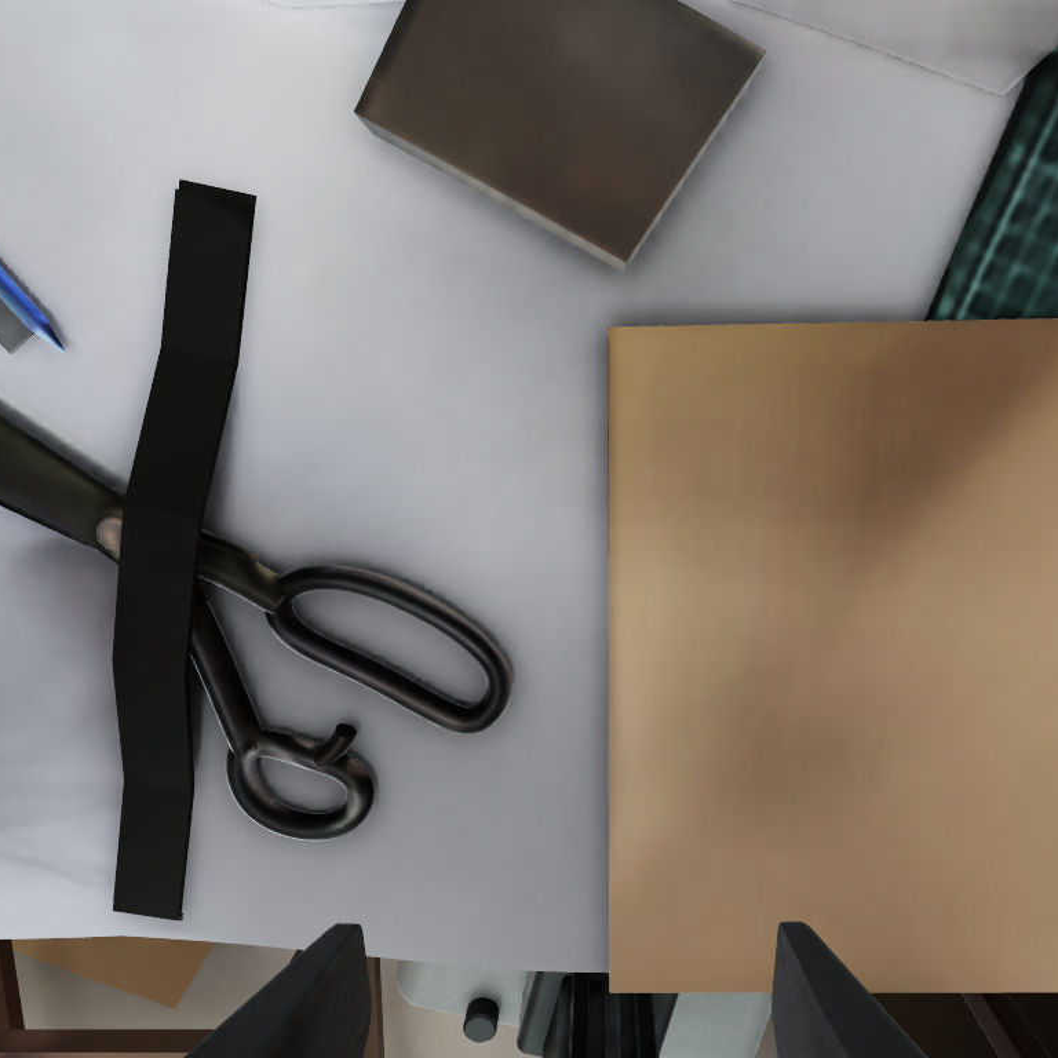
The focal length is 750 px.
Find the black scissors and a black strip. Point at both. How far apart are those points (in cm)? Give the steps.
Black scissors: at (274, 590), depth ~ 25.3 cm
Black strip: at (197, 312), depth ~ 24.4 cm
Difference across the image ~ 9.4 cm
Depth difference = 25.3 - 24.4 = 0.9 cm
Straight-line distance = sqrt(difference across the image**2 + depth difference**2) = sqrt(9.4**2 + 0.9**2) = 9.4 cm
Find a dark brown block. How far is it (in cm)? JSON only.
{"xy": [610, 163], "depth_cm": 21.9}
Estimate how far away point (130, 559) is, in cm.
24.5
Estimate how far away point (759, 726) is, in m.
0.269
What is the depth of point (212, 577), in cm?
25.0
